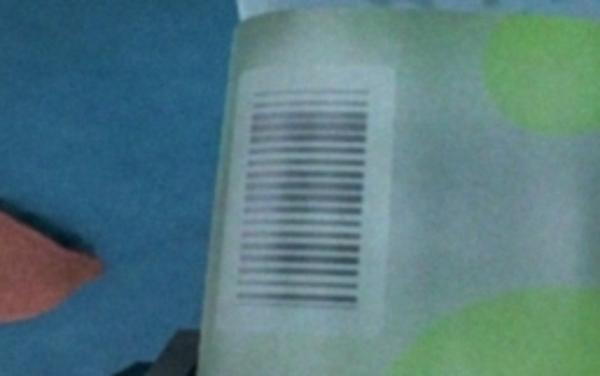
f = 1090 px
The segment joining the surface at x=423, y=138 and the plastic bottle at x=442, y=52 has a length of 1.1 cm.
The depth at the plastic bottle at x=442, y=52 is 12.6 cm.
Taking depth into account, the surface at x=43, y=223 and the surface at x=22, y=15 are 9.7 cm apart.
Judging by eye, the surface at x=22, y=15 is 24.1 cm from the camera.
